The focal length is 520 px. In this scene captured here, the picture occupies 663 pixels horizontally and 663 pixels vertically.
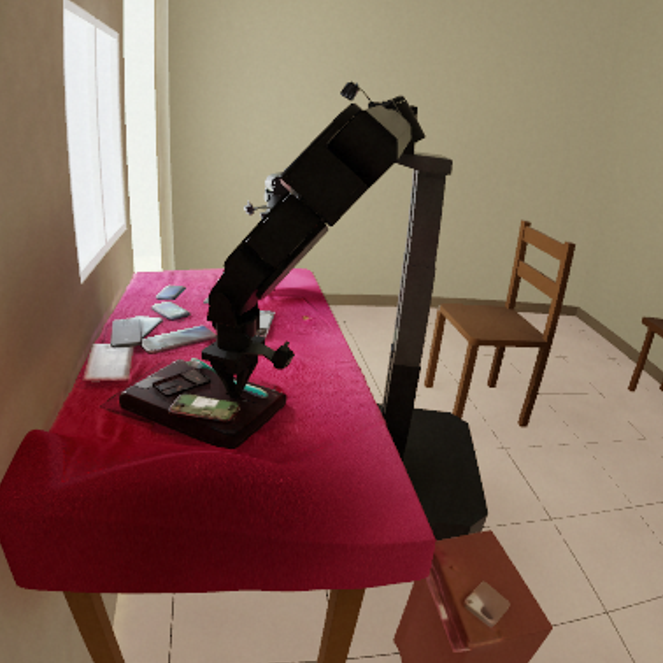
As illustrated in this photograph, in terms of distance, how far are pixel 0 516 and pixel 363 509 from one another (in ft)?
1.584

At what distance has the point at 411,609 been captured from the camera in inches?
44.86

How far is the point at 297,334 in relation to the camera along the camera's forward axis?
121.1 centimetres

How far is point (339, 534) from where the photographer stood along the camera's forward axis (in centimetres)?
62.8

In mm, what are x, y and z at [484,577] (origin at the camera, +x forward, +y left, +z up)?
(988, -344, -510)

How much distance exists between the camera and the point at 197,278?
61.26 inches

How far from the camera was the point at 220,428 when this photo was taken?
78.5 cm

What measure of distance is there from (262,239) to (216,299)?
0.116 meters

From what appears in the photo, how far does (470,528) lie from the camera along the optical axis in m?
1.353

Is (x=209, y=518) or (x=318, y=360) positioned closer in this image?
(x=209, y=518)

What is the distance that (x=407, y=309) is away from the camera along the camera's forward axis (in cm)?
136.6

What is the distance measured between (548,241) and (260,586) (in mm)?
1977

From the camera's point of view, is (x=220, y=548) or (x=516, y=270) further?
(x=516, y=270)

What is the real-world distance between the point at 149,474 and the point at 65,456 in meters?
0.132

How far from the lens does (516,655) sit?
0.884 m

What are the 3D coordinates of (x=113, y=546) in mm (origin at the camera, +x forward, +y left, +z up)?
(551, 264, -259)

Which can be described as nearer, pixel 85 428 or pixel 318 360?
pixel 85 428
